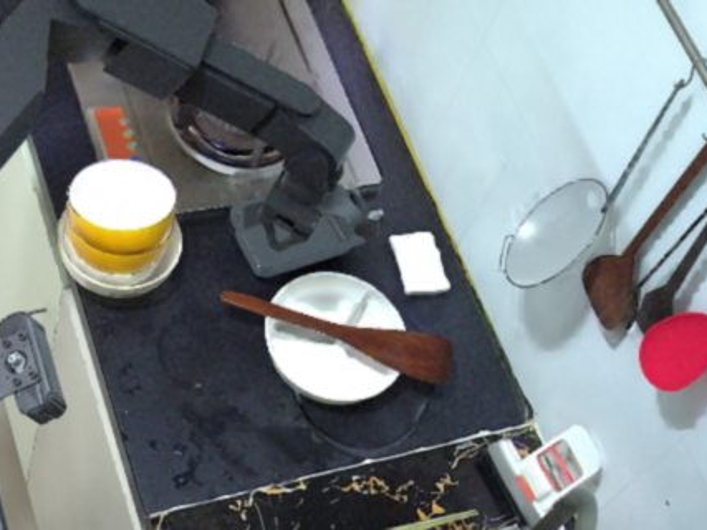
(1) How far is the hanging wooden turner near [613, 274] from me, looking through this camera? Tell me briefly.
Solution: 1.63 m or so.
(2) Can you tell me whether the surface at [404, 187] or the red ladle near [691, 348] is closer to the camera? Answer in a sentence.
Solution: The red ladle near [691, 348] is closer.
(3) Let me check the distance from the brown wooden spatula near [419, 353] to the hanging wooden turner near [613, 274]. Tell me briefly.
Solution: About 0.33 m apart.
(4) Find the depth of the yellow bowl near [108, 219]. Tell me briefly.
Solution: Looks like 1.78 m.
